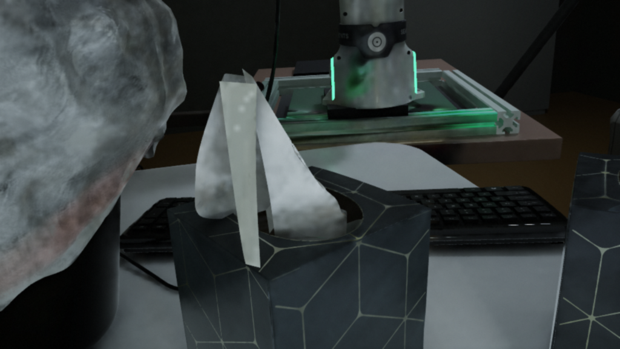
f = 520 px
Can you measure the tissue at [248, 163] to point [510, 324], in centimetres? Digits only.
27.7
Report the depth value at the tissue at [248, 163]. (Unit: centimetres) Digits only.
22.6
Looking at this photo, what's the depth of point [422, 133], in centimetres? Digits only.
90.1
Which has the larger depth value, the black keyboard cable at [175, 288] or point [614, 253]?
black keyboard cable at [175, 288]
